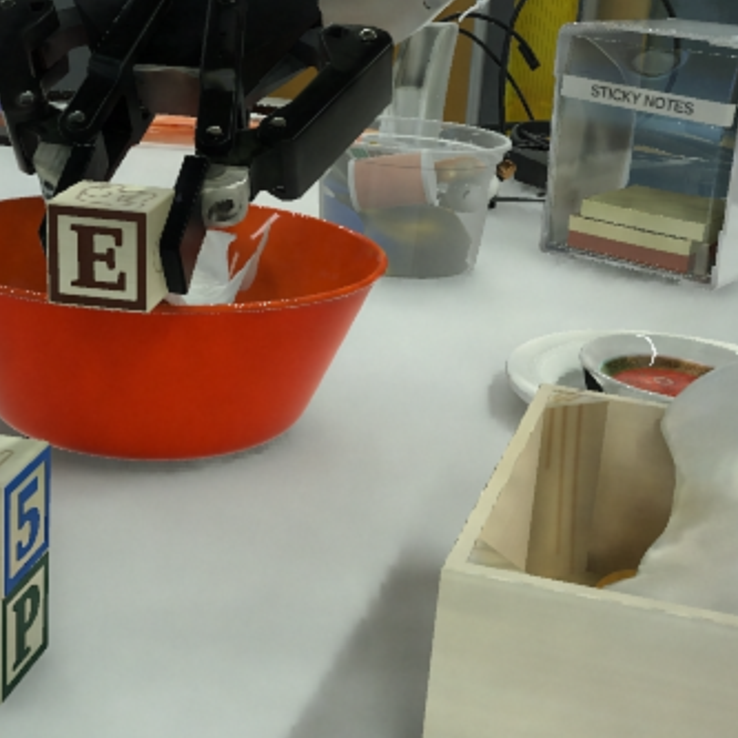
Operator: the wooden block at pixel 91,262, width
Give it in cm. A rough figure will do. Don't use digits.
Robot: Three centimetres.
